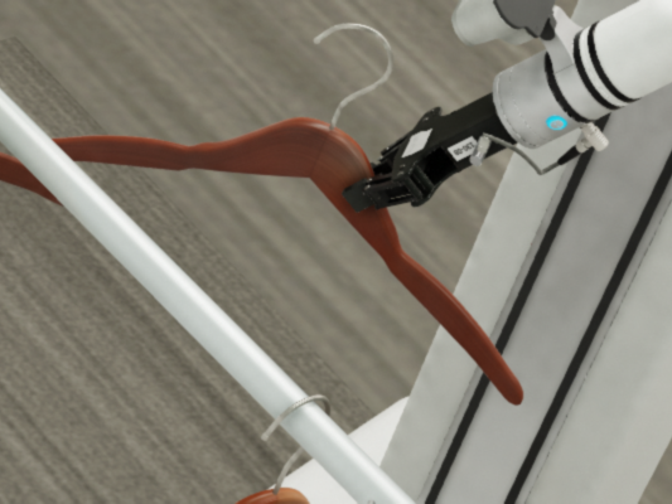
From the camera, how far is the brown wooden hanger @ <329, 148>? 194 centimeters.
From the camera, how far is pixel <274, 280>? 377 centimeters.
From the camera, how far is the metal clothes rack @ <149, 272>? 184 centimeters.
